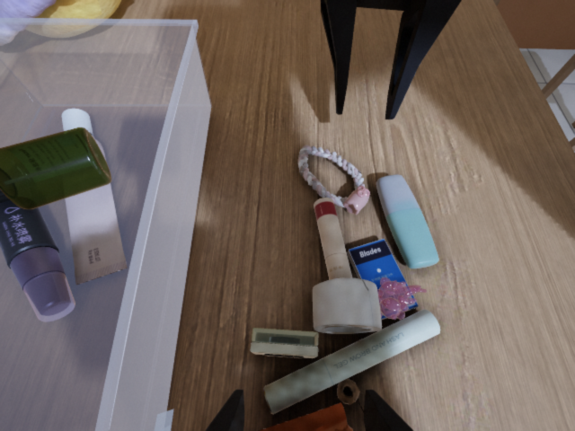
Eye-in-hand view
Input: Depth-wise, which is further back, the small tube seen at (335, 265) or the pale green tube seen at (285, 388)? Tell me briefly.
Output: That's the small tube.
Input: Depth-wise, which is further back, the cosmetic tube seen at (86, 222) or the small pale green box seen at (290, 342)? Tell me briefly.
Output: That's the cosmetic tube.
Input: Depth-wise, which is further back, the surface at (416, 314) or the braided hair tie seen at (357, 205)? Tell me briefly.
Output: That's the braided hair tie seen at (357, 205).
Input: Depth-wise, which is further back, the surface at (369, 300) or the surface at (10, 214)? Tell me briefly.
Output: That's the surface at (10, 214).
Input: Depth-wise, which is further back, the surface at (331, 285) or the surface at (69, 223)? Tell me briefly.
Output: That's the surface at (69, 223).
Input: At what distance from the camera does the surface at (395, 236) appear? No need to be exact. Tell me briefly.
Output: About 8 inches from the camera.
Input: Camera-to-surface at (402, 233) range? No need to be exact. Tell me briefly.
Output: Depth: 8 inches.
